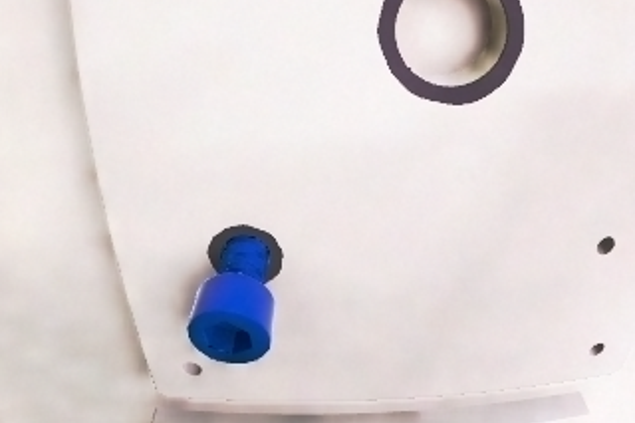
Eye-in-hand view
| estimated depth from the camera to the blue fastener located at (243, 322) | 6.6 centimetres. |
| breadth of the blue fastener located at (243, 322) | 1.2 centimetres. |
